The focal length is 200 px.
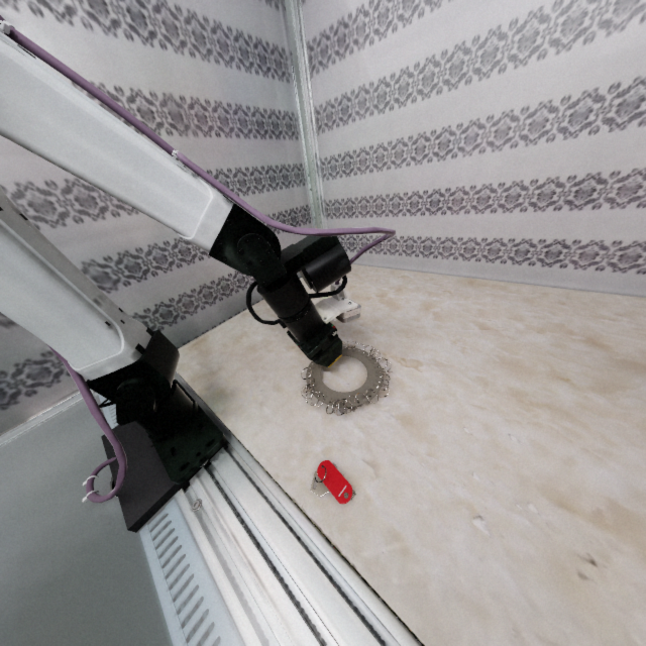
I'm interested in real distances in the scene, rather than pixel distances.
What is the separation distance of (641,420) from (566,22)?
2.192ft

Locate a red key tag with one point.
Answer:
[324, 485]

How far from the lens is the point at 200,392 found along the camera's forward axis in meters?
0.394

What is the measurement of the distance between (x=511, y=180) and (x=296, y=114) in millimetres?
681

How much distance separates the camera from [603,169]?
409mm

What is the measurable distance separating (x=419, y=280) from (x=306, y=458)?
59.5cm

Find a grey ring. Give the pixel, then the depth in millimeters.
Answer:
(364, 393), 327 millimeters

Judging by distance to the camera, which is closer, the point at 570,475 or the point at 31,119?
the point at 31,119

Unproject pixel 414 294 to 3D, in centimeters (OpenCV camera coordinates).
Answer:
(26.4, -8.3, 57.8)

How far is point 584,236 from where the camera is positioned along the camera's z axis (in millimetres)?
466

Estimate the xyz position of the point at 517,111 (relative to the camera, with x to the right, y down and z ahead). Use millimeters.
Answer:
(423, -461, 435)

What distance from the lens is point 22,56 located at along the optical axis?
0.398ft

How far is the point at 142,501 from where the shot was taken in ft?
0.801

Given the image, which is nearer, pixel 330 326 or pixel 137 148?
pixel 137 148

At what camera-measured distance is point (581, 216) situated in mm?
454

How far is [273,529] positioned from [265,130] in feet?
3.007

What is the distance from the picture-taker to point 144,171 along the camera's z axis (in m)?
0.161

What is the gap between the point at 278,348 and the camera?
467 millimetres

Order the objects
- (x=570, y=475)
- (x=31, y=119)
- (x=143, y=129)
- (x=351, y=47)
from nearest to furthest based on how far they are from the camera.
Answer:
1. (x=31, y=119)
2. (x=143, y=129)
3. (x=570, y=475)
4. (x=351, y=47)
